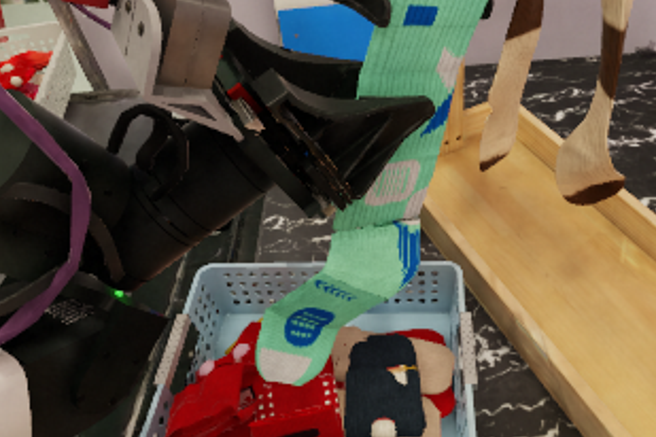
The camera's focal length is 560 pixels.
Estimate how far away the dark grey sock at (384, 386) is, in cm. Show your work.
Physical span: about 7.1 cm
Endpoints: (346, 389), (420, 385)
Span in the image = sqrt((420 - 346)^2 + (389 - 385)^2) = 74 px
Depth = focal length * physical span / span in the image = 560 * 7.1 / 74 = 53.7 cm
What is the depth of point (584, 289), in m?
0.669
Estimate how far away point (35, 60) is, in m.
1.021
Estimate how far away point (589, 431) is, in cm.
53.7
